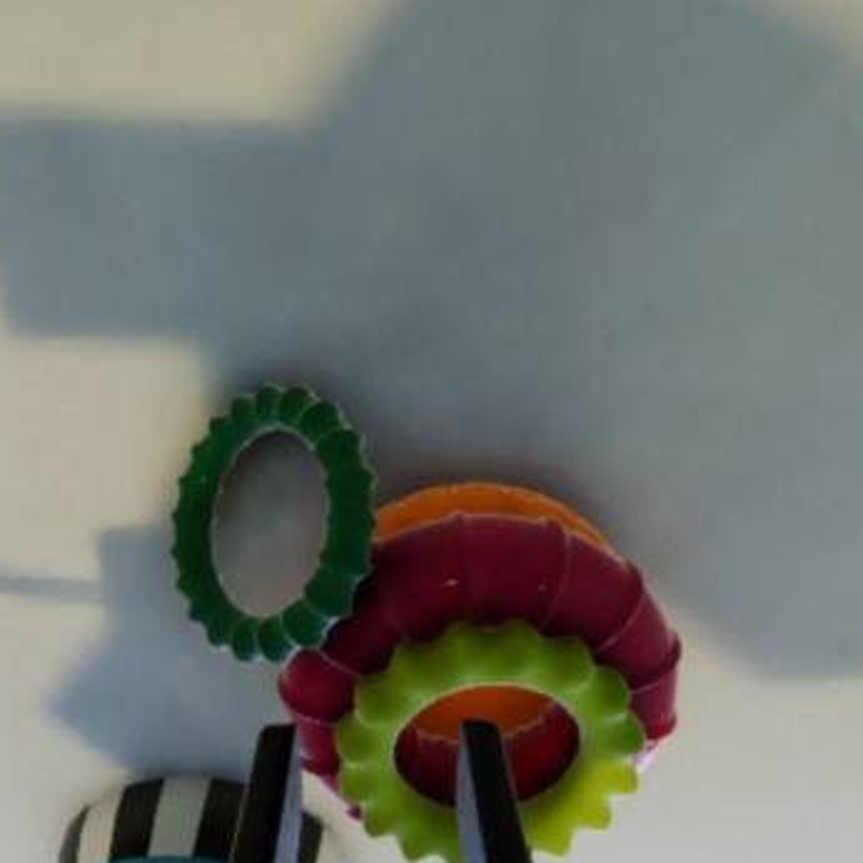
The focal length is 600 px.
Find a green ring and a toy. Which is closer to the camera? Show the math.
Green ring: at (320, 589), depth ≈ 11.9 cm
Toy: at (98, 831), depth ≈ 19.3 cm
Compare the depths: 11.9 < 19.3
Closer to the camera: green ring
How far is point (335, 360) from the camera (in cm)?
15.0
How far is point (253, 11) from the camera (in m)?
0.123
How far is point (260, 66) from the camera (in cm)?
12.7
